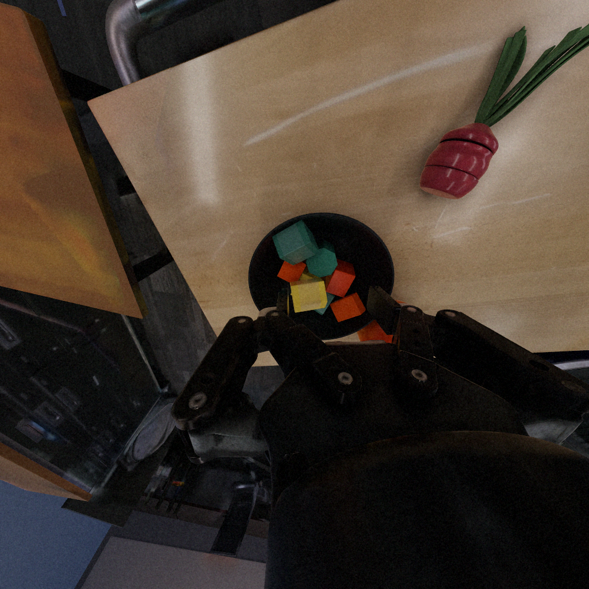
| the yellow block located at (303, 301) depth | 22.3 cm |
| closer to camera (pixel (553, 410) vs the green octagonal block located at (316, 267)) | pixel (553, 410) |
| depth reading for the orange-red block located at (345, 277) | 23.9 cm |
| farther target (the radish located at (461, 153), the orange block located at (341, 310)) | the orange block |
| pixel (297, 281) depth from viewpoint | 24.3 cm |
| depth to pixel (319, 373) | 6.8 cm |
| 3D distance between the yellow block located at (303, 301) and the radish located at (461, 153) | 19.6 cm |
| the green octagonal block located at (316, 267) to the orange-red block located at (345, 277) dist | 3.9 cm |
